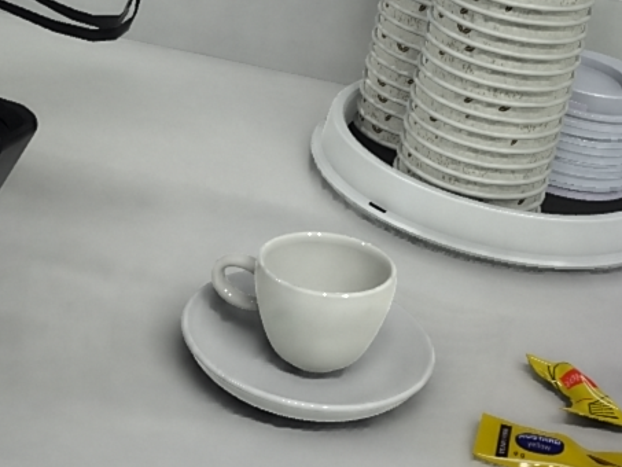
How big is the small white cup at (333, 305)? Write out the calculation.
Actual size ~ 6.6 cm
Opposite edges: (270, 240), (370, 343)
Size in pixels = sqrt((370 - 270)**2 + (343 - 240)**2) = 144 px
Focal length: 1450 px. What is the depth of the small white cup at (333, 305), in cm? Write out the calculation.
Distance from the camera = focal length * actual size / size in pixels = 1450 * 6.6 / 144 = 66.5 cm
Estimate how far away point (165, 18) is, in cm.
102.7
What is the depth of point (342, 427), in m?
0.641
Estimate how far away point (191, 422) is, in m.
0.625
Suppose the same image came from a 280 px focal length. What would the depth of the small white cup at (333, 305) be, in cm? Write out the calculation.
Distance from the camera = focal length * actual size / size in pixels = 280 * 6.6 / 144 = 12.8 cm
